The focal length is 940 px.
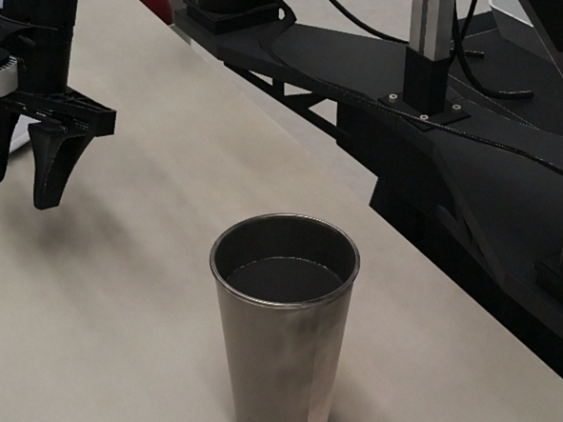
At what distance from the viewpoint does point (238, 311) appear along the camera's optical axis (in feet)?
1.773

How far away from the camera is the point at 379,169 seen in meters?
0.973

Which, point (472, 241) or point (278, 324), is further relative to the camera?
point (472, 241)

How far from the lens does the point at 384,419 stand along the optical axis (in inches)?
25.46

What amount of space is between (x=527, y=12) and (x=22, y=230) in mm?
470

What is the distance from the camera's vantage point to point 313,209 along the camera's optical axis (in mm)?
852

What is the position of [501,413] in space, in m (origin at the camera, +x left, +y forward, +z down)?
(-0.154, 0.652, 0.142)

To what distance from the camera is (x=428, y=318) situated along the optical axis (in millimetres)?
733

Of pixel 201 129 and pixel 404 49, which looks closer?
pixel 201 129

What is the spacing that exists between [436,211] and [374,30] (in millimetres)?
292

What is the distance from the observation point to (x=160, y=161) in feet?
2.999

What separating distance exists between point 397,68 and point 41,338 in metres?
0.492

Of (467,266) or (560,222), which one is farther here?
(467,266)

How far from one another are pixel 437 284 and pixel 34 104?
34.9 centimetres

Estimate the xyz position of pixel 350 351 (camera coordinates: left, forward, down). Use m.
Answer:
(-0.052, 0.702, 0.105)

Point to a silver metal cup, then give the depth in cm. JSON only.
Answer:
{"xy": [298, 305], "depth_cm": 52.2}

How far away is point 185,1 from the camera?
3.632 ft

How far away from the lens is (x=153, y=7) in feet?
7.086
